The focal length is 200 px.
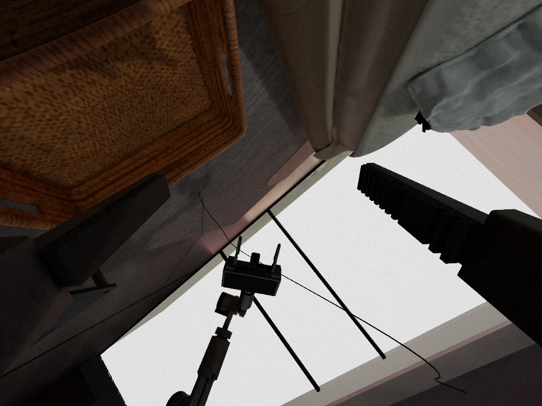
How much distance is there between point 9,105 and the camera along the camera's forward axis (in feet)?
0.86

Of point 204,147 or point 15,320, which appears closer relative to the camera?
point 15,320

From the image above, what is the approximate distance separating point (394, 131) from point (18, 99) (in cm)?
88.1

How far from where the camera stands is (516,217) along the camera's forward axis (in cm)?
4.0

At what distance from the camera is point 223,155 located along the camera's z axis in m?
0.98

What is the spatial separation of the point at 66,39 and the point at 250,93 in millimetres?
641

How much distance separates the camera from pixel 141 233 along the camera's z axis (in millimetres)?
1085

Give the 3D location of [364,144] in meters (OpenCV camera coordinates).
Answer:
(0.378, -0.236, 0.790)

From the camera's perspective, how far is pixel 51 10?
7.52 inches

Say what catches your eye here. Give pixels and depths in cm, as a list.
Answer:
- floor mat [292, 163]: 192.4 cm
- white clothes [459, 86]: 32.0 cm

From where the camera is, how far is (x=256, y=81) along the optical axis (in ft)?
2.34

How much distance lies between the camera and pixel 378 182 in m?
0.08

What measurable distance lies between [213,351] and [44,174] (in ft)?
1.89

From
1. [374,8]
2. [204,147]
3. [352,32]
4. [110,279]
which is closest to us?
[374,8]

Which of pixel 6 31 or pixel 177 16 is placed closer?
pixel 6 31

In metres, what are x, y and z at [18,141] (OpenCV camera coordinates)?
(-0.385, -0.093, 0.299)

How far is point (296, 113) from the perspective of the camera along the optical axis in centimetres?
112.4

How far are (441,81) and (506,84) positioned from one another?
81 mm
